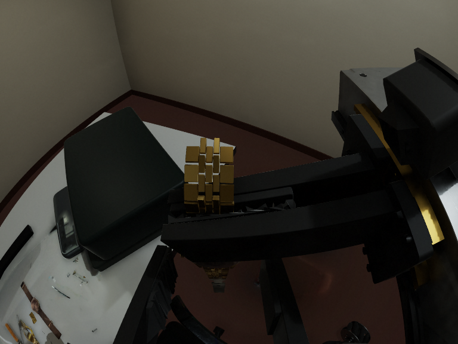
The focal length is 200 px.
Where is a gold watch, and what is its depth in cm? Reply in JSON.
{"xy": [227, 206], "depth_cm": 6.4}
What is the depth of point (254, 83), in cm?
152.9
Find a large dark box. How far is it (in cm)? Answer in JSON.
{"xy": [104, 153], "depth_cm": 45.2}
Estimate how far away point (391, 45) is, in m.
0.757
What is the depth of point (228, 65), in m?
1.529
